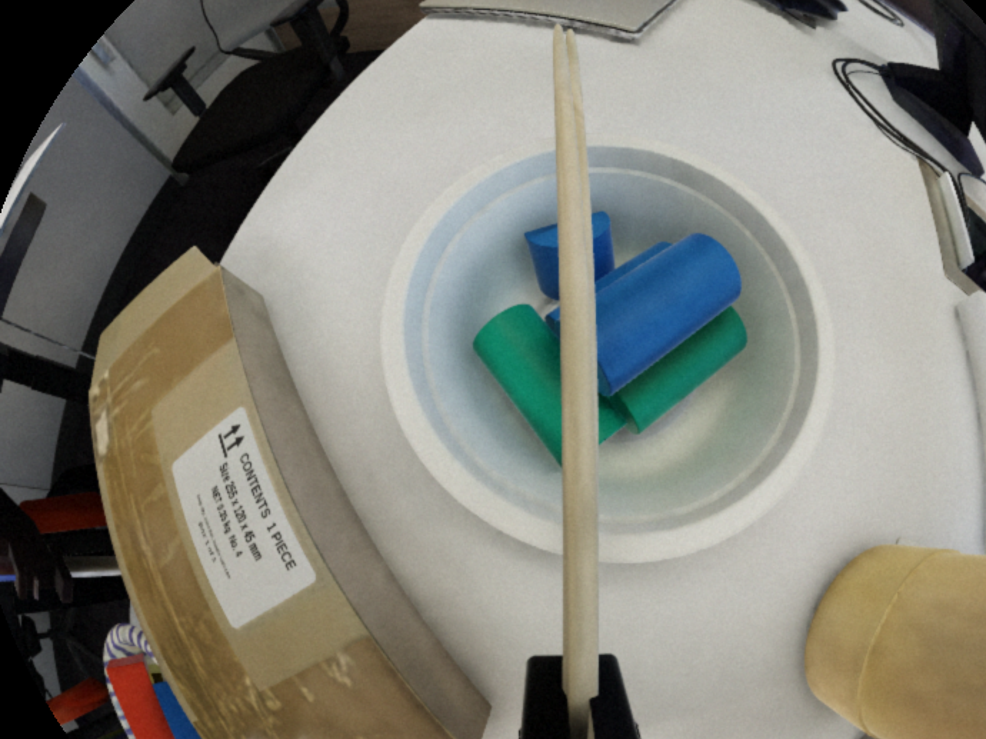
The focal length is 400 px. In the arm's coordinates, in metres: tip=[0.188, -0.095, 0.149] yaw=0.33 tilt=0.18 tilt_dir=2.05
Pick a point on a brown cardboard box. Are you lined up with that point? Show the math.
Brown cardboard box: pixel (256, 658)
Going straight down, the gripper lands at: (566, 587)
Gap right in the picture ≈ -0.117 m
Gap up in the picture ≈ -0.030 m
Picture right, in the arm's axes = (cos(yaw), sin(yaw)) = (cos(0.33), sin(0.33)) = (0.946, 0.324)
Picture up, in the arm's axes = (-sin(yaw), cos(yaw)) = (-0.324, 0.946)
Move = gap right × picture right + gap up × picture up = -0.117 × (0.946, 0.324) + (-0.030) × (-0.324, 0.946) = (-0.101, -0.066) m
Goal = tip + move = (0.188, -0.095) + (-0.101, -0.066) = (0.087, -0.161) m
Distance to move = √((-0.101)² + (-0.066)²) = 0.121 m
Lined up (within 0.02 m)? 0.121 ≥ 0.02, so no
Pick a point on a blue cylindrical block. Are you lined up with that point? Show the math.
Blue cylindrical block: pixel (665, 302)
Going straight down, the gripper lands at: (566, 587)
Gap right in the picture ≈ 0.029 m
Gap up in the picture ≈ 0.098 m
Picture right, in the arm's axes = (cos(yaw), sin(yaw)) = (cos(0.33), sin(0.33)) = (0.946, 0.324)
Picture up, in the arm's axes = (-sin(yaw), cos(yaw)) = (-0.324, 0.946)
Move = gap right × picture right + gap up × picture up = 0.029 × (0.946, 0.324) + 0.098 × (-0.324, 0.946) = (-0.004, 0.102) m
Goal = tip + move = (0.188, -0.095) + (-0.004, 0.102) = (0.184, 0.007) m
Distance to move = √((-0.004)² + 0.102²) = 0.102 m
Lined up (within 0.02 m)? 0.102 ≥ 0.02, so no
